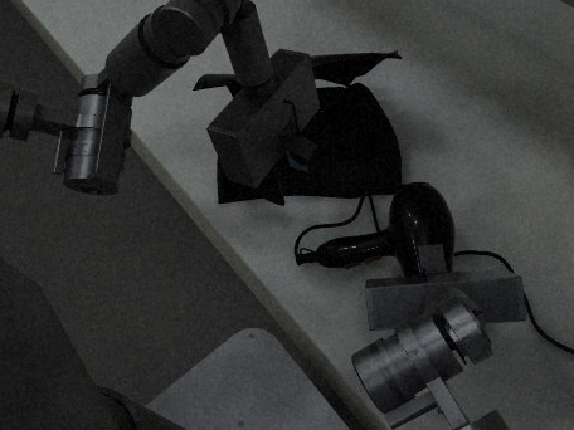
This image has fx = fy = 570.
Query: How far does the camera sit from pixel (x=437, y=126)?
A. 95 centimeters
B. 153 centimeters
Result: A
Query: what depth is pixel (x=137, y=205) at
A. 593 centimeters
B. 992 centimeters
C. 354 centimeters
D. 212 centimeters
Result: D
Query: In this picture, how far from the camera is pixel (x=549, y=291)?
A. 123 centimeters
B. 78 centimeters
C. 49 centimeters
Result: B
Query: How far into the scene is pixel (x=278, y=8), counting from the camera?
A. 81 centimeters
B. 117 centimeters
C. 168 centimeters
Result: B
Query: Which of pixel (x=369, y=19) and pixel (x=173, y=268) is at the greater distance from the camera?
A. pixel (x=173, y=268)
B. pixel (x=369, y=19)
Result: A
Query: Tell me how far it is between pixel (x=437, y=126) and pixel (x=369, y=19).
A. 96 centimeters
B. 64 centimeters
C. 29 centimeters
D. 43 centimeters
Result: C
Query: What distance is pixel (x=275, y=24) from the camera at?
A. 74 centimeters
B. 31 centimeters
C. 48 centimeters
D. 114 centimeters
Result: D
